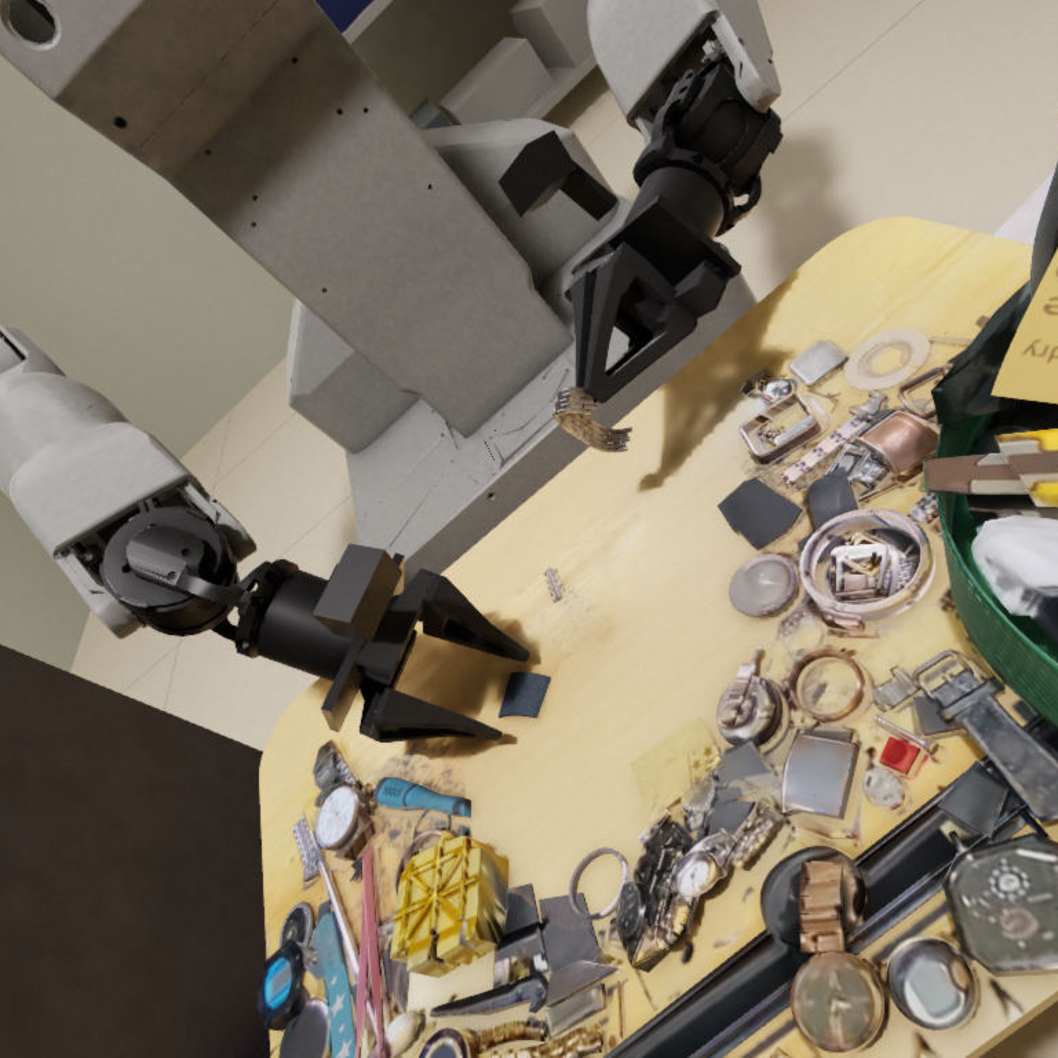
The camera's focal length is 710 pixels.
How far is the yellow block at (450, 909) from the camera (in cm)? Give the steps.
Actual size ≈ 7.3 cm
Opposite edges: (436, 977), (466, 836)
Size in the image = √((466 - 436)² + (977 - 836)²) = 144 px
Depth = focal length × actual size / size in the image = 710 × 7.3 / 144 = 36.0 cm
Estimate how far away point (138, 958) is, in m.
0.48
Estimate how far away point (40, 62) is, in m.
0.47
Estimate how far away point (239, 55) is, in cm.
53.8
